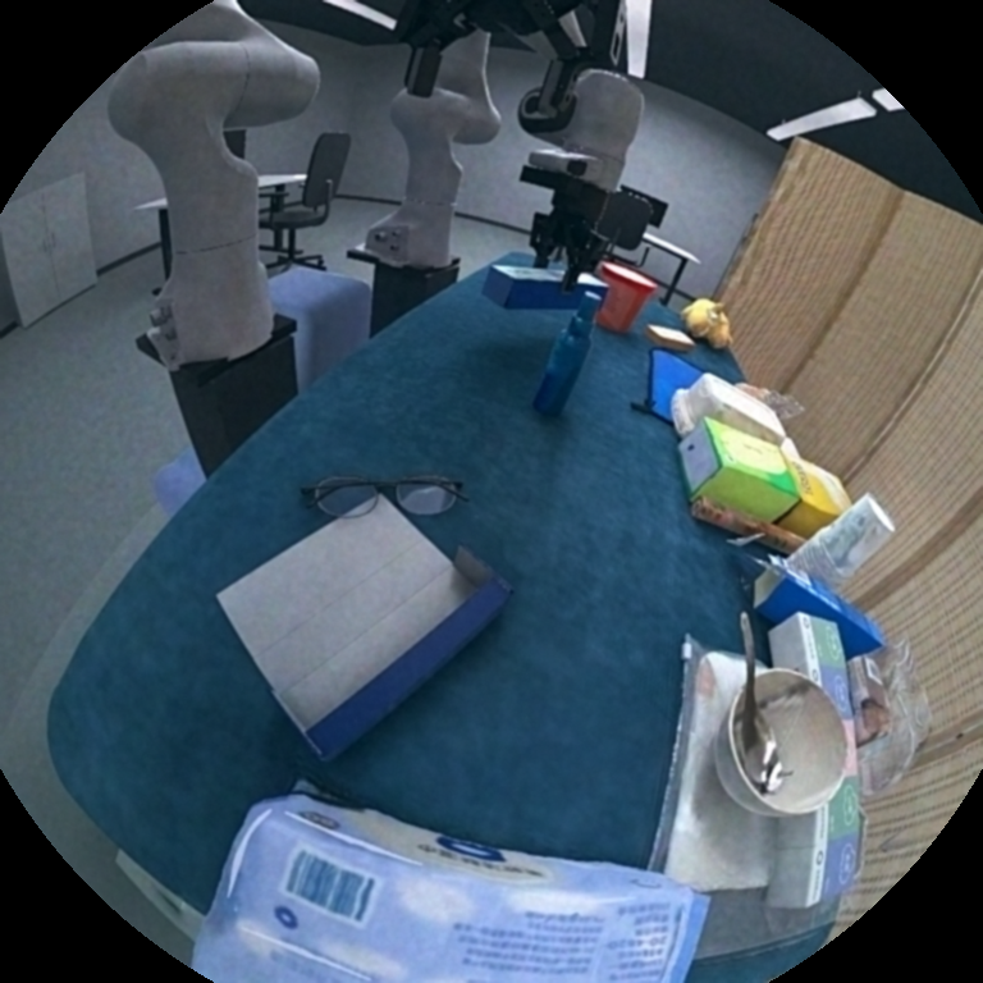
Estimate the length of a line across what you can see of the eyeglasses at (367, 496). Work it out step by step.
True size: about 12.4 cm
Edges: (314, 496), (467, 496)
Apparent size = 467 - 314 = 153 px
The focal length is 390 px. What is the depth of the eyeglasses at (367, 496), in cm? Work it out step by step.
Depth = focal length * true size / apparent size = 390 * 12.4 / 153 = 31.6 cm
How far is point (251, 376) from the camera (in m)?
0.419
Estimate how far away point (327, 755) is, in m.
0.157
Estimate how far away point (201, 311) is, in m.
0.324
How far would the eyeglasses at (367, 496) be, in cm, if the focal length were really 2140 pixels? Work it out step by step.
Depth = focal length * true size / apparent size = 2140 * 12.4 / 153 = 173.4 cm
